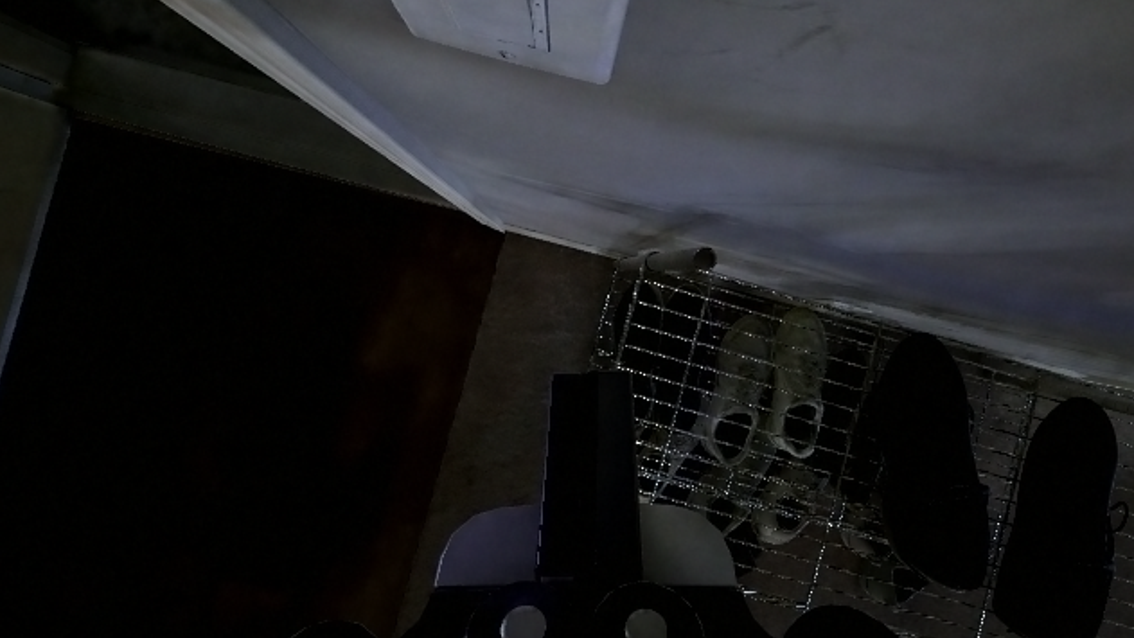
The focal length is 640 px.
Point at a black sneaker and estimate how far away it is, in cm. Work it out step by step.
Location: (922, 451)
Edge pixels: (928, 332), (933, 581)
Span in pixels = √((933 - 928)² + (581 - 332)²) = 249 px
Actual span ≈ 30.6 cm
Depth = focal length × actual span / span in pixels = 640 × 30.6 / 249 = 78.7 cm
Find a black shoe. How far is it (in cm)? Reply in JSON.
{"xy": [1066, 486], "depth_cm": 81.8}
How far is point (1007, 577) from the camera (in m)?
0.853
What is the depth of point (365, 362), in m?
1.417
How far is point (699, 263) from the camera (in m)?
0.620
